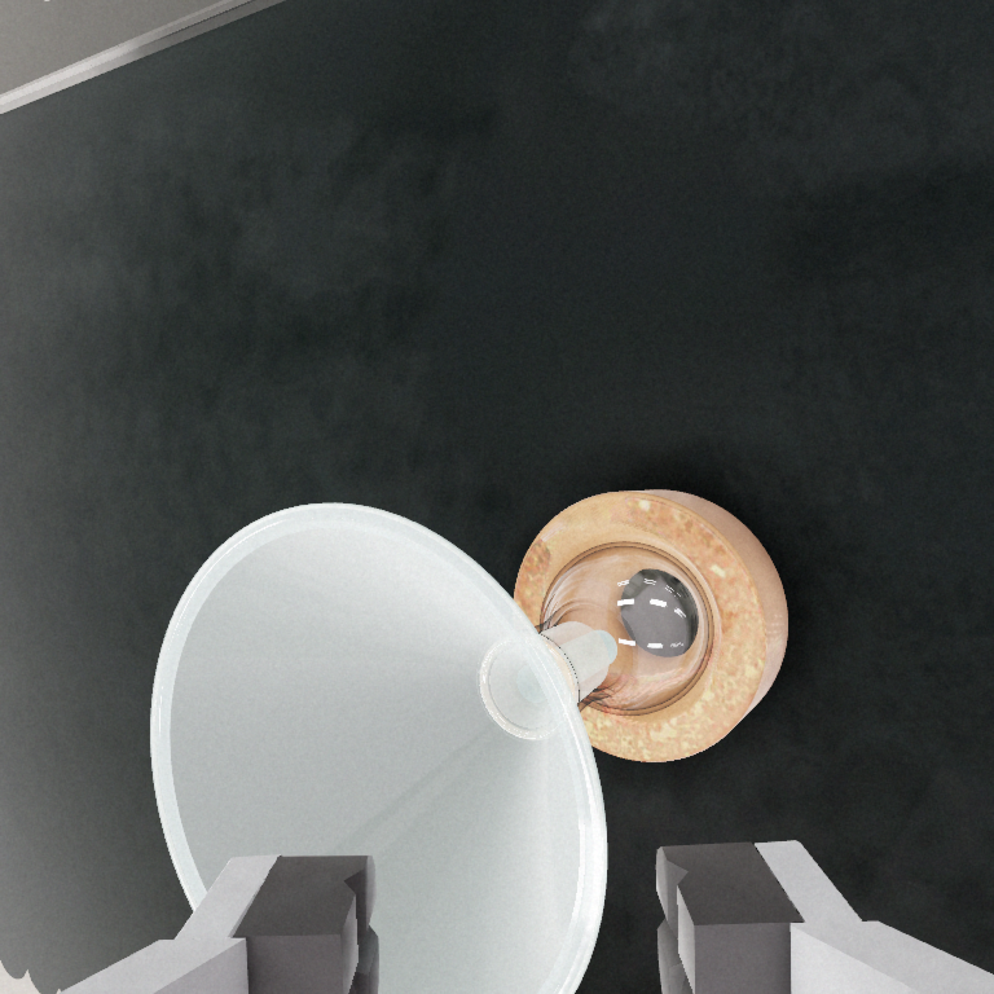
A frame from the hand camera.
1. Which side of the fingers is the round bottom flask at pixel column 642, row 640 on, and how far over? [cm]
From here, 3 cm right.
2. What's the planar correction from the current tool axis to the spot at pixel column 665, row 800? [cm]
Move the gripper 5 cm right and 6 cm down.
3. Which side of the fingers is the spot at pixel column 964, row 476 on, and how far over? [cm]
From here, 12 cm right.
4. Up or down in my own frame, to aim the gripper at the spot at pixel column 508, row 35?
In the end effector's frame, the vertical direction toward the spot at pixel column 508, row 35 is up.
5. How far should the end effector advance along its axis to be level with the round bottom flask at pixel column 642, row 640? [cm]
12 cm more.
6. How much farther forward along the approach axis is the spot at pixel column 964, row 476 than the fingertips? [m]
Approximately 0.13 m.
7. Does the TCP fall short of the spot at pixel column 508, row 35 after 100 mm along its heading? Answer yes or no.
Yes.
